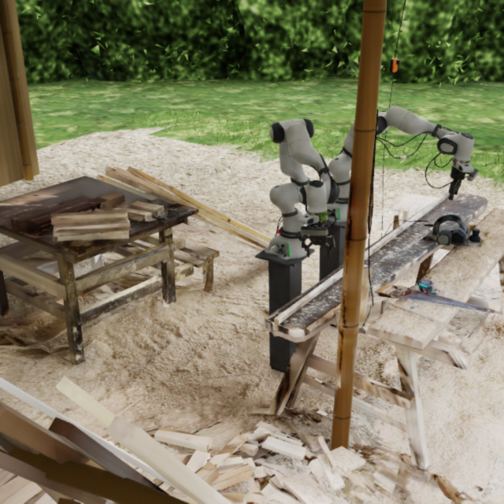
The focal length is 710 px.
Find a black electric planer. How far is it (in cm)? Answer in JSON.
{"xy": [454, 237], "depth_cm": 380.8}
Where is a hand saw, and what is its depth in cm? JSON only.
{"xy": [409, 291], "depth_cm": 332.3}
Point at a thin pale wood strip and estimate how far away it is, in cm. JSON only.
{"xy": [322, 286], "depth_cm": 338.3}
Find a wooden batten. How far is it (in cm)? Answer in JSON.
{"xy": [325, 316], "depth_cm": 312.1}
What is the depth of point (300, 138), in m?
3.318
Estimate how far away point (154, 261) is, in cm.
423.7
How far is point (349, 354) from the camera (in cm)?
306.7
